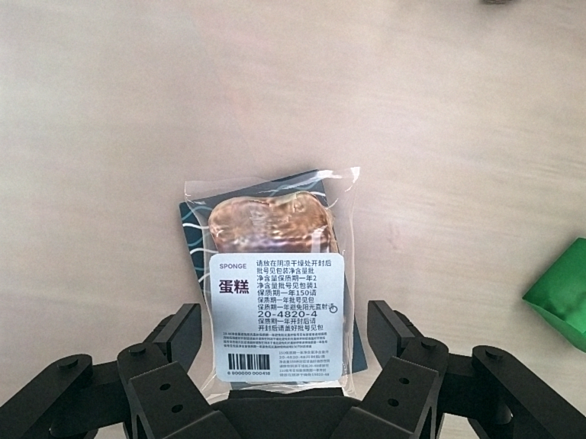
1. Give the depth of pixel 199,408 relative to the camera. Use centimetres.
Roughly 6.6 cm
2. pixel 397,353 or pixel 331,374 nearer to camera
Pixel 397,353
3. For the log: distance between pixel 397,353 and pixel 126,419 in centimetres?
Roughly 9.2 cm
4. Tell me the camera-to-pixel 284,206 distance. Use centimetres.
Roughly 15.9 cm
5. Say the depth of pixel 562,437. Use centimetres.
Roughly 6.4 cm
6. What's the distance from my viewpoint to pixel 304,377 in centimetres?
Roughly 15.5 cm
